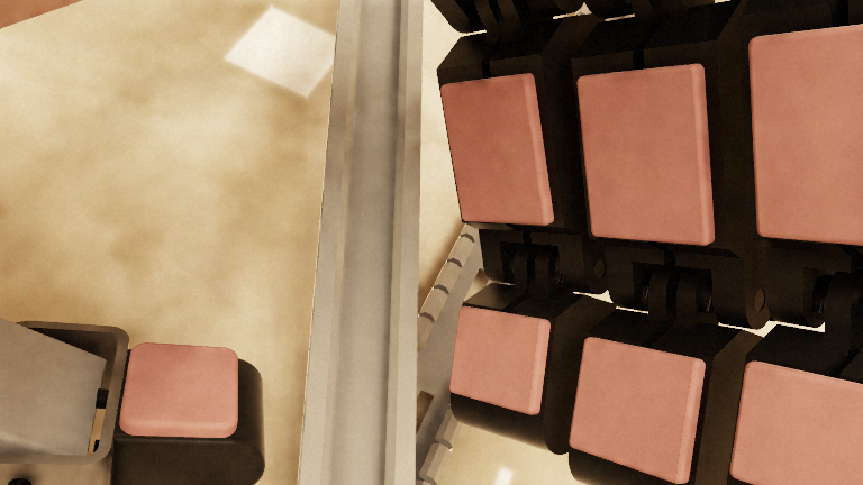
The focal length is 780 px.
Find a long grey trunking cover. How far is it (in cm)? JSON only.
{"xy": [381, 116], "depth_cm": 20.9}
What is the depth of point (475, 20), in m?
0.162
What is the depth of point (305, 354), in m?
0.241
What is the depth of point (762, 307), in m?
0.136
